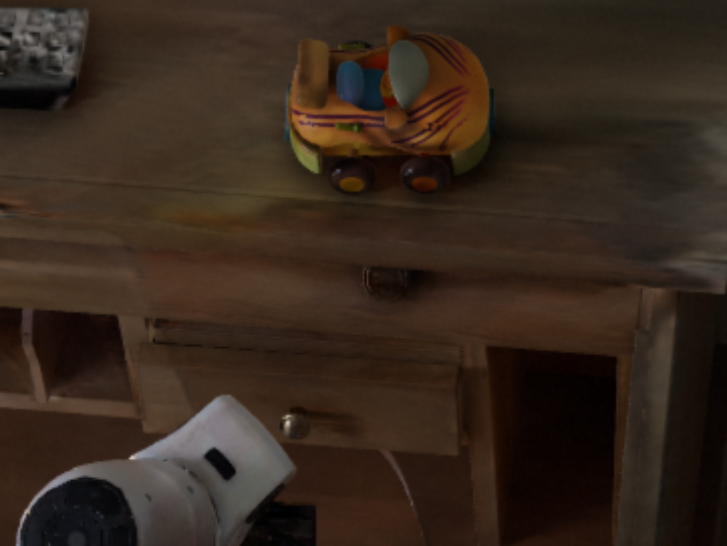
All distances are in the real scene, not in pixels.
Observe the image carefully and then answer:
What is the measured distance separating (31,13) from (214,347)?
0.846ft

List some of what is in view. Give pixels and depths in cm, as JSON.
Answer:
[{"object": "orange toy car", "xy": [433, 99], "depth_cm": 324.2}]

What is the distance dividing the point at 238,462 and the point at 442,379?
0.249 metres

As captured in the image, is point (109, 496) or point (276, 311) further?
point (276, 311)

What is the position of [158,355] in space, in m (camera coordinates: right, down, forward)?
(-0.129, 0.052, 3.445)

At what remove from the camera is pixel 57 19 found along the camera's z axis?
3.326 metres

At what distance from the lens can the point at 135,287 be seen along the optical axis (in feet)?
10.886

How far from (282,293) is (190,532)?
220 mm

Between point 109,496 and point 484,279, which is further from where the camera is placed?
point 484,279

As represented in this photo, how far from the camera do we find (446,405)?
343.4 centimetres

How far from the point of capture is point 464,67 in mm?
3263

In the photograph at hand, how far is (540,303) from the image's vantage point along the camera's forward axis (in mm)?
3288

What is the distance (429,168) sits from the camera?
3.251 m

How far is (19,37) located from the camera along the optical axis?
332.3 cm

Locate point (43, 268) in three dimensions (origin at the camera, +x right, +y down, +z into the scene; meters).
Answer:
(-0.194, -0.002, 3.325)

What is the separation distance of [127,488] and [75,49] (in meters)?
0.342

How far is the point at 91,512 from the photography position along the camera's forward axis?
121.13 inches
